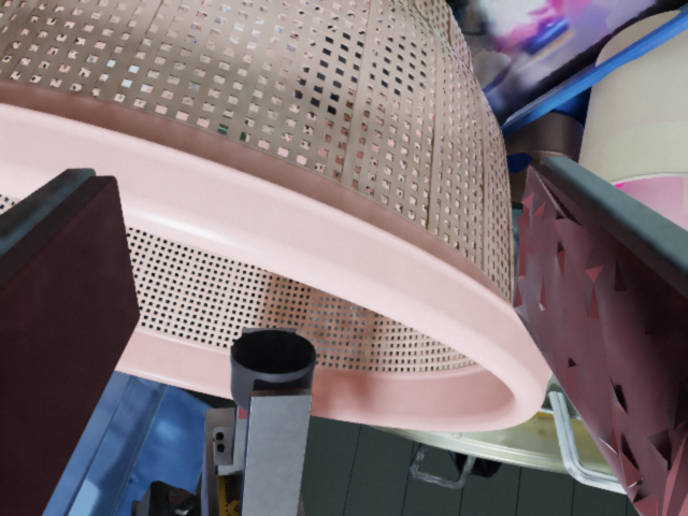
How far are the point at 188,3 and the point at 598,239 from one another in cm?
18.0

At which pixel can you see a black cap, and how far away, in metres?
[284,360], 0.258 metres

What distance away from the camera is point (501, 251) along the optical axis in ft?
0.876

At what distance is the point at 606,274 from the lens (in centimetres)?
5.9

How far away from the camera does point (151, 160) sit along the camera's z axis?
0.517 feet

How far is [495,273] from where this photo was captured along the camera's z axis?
0.823ft

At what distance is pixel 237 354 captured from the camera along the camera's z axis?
0.803ft

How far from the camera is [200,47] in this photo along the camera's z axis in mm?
195

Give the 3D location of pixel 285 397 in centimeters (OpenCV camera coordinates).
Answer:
(-2.1, 5.0, 22.2)

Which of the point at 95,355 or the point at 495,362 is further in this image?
the point at 495,362

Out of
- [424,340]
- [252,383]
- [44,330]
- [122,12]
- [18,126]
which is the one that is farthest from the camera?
[424,340]

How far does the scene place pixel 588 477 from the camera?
396 mm

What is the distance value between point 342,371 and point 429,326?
0.308m

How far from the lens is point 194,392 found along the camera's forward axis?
5.430 feet

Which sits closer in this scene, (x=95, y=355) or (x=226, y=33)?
(x=95, y=355)

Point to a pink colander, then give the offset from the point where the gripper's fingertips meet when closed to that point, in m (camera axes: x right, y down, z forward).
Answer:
[305,223], offset (-0.008, -0.008, 0.083)

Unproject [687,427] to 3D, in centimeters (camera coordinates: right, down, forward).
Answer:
(2.6, 1.3, 4.7)

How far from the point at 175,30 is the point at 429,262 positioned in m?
0.109

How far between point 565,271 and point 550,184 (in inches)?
0.44
